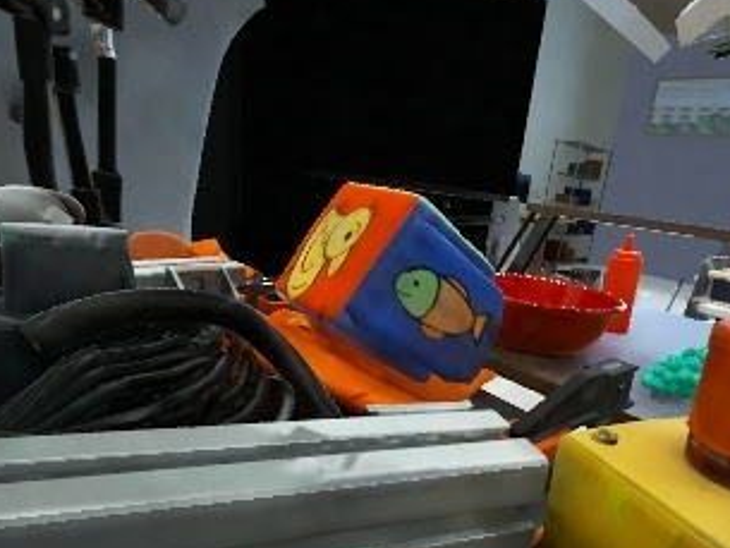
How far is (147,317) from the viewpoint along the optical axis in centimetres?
20.1

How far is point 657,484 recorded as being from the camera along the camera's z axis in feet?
0.393

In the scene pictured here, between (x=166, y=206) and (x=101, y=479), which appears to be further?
(x=166, y=206)

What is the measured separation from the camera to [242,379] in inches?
8.71

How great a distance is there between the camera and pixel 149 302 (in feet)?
0.661

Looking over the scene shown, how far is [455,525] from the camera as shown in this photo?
14.5cm

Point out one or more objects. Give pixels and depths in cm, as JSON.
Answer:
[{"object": "red bowl", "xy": [539, 309], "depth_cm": 38.5}, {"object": "colourful cloth cube", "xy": [405, 317], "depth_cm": 24.0}, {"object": "yellow emergency stop box", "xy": [640, 534], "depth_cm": 11.4}]

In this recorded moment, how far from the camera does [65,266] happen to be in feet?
0.664

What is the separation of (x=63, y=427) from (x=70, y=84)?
0.432m

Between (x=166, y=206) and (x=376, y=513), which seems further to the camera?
(x=166, y=206)

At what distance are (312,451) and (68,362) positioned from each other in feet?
0.293

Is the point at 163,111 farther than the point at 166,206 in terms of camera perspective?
No

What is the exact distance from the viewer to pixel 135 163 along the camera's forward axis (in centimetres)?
77.3

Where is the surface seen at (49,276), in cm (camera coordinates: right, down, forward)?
(-11.0, 0.4, 20.1)

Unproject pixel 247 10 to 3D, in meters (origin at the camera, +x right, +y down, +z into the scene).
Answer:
(-0.167, -0.394, 0.876)

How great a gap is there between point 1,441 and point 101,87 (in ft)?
1.649

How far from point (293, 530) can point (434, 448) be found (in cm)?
4.6

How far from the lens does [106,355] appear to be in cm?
18.1
